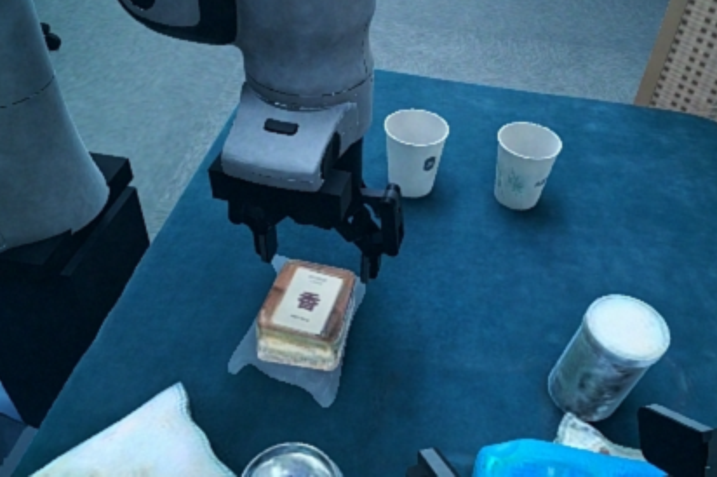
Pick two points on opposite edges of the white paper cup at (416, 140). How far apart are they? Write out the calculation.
Real span ≈ 10.0 cm
Edge pixels: (416, 110), (416, 196)
Span in the image = 196 - 110 = 86 px
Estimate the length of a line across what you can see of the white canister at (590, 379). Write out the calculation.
Real span ≈ 6.0 cm
Edge pixels: (558, 360), (622, 398)
Span in the image = √((622 - 558)² + (398 - 360)²) = 74 px
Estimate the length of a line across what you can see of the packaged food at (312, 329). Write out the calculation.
Real span ≈ 8.0 cm
Edge pixels: (259, 310), (346, 342)
Span in the image = √((346 - 259)² + (342 - 310)²) = 93 px
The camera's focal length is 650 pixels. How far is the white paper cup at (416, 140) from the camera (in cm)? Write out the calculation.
Distance from the camera = focal length × real span / span in the image = 650 × 10.0 / 86 = 75.6 cm
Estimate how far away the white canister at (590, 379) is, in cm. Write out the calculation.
Distance from the camera = focal length × real span / span in the image = 650 × 6.0 / 74 = 52.7 cm
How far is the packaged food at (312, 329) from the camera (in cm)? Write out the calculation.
Distance from the camera = focal length × real span / span in the image = 650 × 8.0 / 93 = 55.9 cm
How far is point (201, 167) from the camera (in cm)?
75.7
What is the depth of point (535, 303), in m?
0.652
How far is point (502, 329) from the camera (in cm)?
62.3
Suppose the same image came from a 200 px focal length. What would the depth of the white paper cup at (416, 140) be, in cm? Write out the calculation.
Distance from the camera = focal length × real span / span in the image = 200 × 10.0 / 86 = 23.3 cm
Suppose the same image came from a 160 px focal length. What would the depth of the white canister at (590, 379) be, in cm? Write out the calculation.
Distance from the camera = focal length × real span / span in the image = 160 × 6.0 / 74 = 13.0 cm
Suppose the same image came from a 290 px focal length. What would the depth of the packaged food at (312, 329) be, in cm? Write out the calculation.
Distance from the camera = focal length × real span / span in the image = 290 × 8.0 / 93 = 24.9 cm
